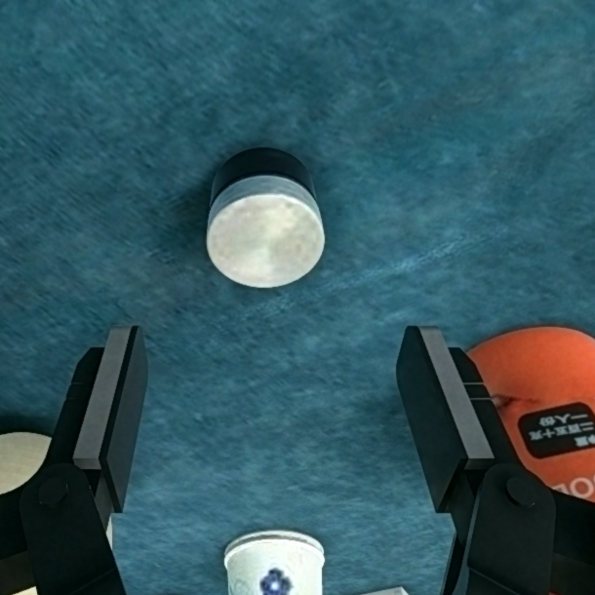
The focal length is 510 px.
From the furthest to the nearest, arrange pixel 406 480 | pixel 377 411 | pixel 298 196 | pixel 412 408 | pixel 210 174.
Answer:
1. pixel 406 480
2. pixel 377 411
3. pixel 210 174
4. pixel 298 196
5. pixel 412 408

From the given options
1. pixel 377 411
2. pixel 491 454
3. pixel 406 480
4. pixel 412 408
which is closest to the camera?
pixel 491 454

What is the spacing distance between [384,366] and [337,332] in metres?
0.037

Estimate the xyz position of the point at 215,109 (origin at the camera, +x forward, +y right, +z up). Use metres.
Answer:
(0.172, -0.029, 0.067)

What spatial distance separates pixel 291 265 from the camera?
0.587 feet

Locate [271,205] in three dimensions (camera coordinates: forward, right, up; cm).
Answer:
(16.1, -0.9, 3.0)

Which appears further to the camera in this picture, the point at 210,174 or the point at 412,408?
the point at 210,174

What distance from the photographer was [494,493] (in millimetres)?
103

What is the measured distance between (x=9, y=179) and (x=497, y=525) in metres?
0.188

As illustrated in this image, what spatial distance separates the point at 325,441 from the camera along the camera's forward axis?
0.321m

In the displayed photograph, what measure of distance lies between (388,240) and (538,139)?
0.219 ft

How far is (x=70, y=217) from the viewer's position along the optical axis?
7.79 inches

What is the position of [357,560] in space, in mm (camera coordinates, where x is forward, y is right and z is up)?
(438, 44, -200)

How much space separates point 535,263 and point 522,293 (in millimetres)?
17

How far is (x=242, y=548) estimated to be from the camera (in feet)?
1.291

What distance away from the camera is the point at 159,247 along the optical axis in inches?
8.35

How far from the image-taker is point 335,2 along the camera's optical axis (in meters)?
0.151

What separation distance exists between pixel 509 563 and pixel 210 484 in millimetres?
281

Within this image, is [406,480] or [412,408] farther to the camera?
[406,480]

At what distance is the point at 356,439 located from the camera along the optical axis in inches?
12.67

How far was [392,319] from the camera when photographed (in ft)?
0.830

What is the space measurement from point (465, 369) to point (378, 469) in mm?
235

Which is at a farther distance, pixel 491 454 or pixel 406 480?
pixel 406 480
